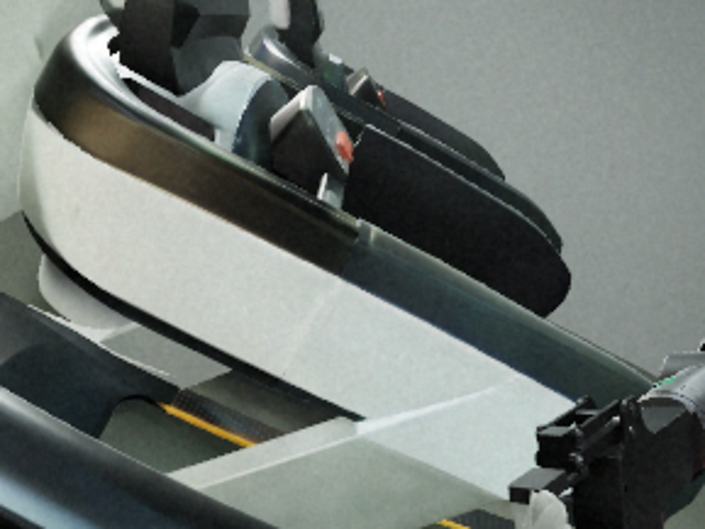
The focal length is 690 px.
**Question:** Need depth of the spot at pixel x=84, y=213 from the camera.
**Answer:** 820 mm.

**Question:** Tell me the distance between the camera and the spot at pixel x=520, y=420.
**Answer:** 899 mm.

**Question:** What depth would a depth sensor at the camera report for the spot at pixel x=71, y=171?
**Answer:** 803 mm.

